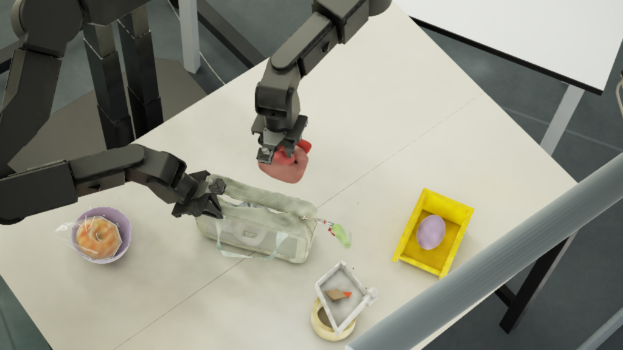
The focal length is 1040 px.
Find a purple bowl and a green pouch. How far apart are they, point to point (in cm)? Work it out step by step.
Purple bowl: pixel (100, 211), depth ≈ 230.6 cm
Green pouch: pixel (290, 228), depth ≈ 219.5 cm
Offset across the image ≈ 42.3 cm
Depth offset = 230.6 - 219.5 = 11.1 cm
Straight-line distance = √(offset across the image² + depth offset²) = √(42.3² + 11.1²) = 43.7 cm
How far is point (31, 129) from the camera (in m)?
2.017
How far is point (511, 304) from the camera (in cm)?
295.8
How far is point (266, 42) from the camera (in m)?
3.559
